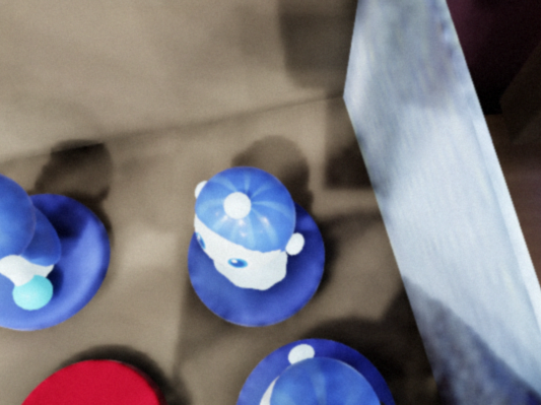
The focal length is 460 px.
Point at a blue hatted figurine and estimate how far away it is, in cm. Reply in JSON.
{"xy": [275, 245], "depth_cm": 11.3}
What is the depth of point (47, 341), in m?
0.144
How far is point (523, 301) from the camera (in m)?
0.080
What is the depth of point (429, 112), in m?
0.101
